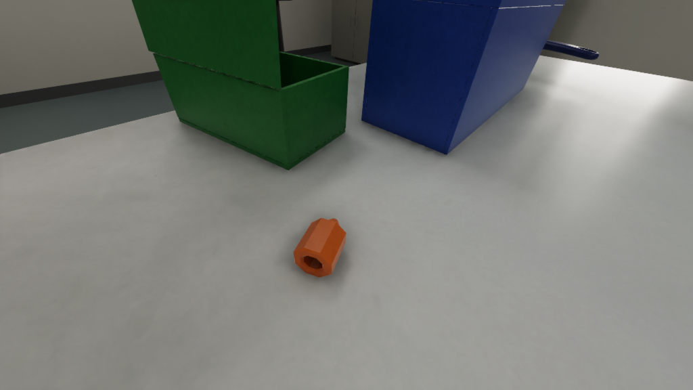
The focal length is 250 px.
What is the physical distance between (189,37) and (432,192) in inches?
9.24

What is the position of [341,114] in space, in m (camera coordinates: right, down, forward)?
(-0.005, -0.085, 0.267)

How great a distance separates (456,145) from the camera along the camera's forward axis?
0.900 ft

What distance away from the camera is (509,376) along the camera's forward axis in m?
0.115

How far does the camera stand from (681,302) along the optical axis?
0.148 metres

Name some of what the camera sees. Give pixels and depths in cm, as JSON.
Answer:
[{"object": "bin", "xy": [216, 74], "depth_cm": 20.9}, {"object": "pot", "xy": [577, 53], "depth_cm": 44.6}, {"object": "orange nozzle", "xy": [319, 250], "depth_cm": 13.4}]

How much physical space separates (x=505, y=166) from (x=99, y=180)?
36.3 centimetres

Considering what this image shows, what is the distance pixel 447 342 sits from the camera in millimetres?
125

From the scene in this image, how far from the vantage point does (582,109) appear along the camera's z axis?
1.303 feet

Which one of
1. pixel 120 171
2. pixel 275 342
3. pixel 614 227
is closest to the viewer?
pixel 275 342

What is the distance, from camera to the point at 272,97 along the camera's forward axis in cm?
18.9

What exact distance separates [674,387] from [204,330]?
0.719ft

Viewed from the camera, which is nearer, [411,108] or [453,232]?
[453,232]

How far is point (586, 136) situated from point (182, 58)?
1.507ft

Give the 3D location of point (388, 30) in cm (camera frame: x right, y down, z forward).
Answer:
(4.1, -15.8, 24.3)

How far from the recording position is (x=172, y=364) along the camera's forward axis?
11.2 centimetres

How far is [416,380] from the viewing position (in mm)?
112

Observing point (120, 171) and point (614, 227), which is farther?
point (120, 171)
